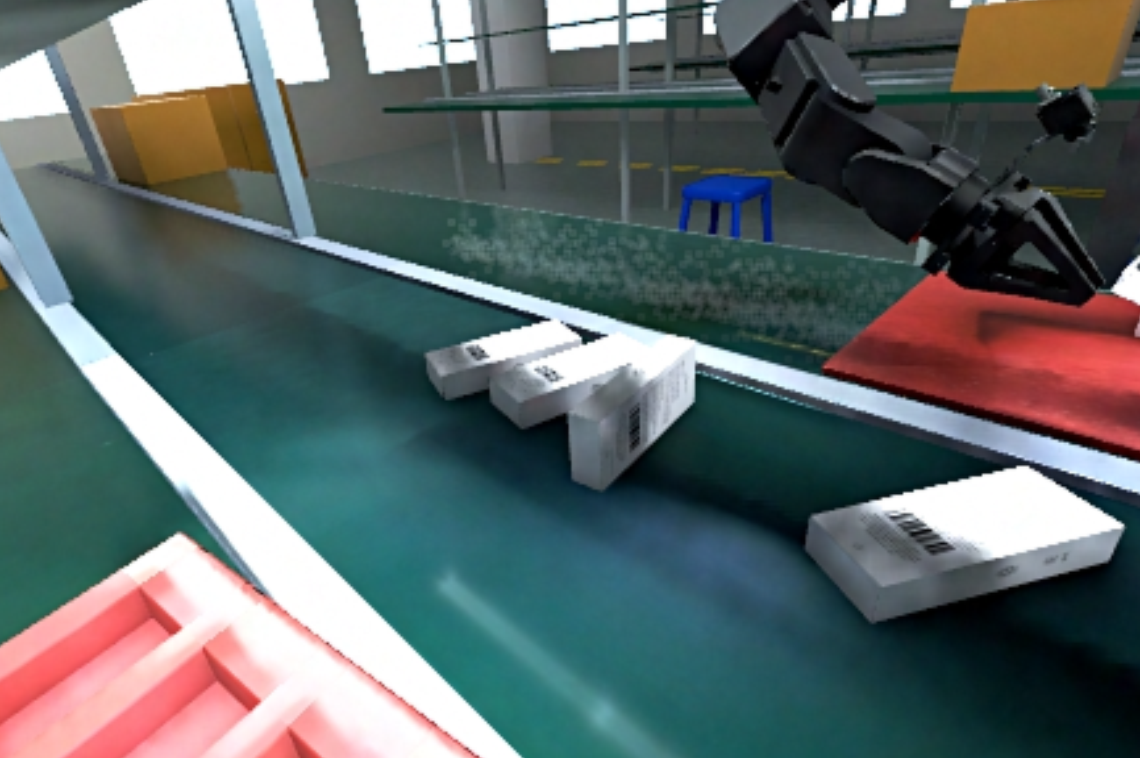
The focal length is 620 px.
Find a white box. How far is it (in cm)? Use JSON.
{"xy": [1030, 546], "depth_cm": 34.9}
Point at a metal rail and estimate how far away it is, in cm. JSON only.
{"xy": [793, 382], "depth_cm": 56.7}
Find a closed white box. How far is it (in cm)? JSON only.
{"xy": [656, 398], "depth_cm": 51.0}
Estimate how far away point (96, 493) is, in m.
0.539
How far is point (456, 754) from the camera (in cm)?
25.5
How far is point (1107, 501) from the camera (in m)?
0.413
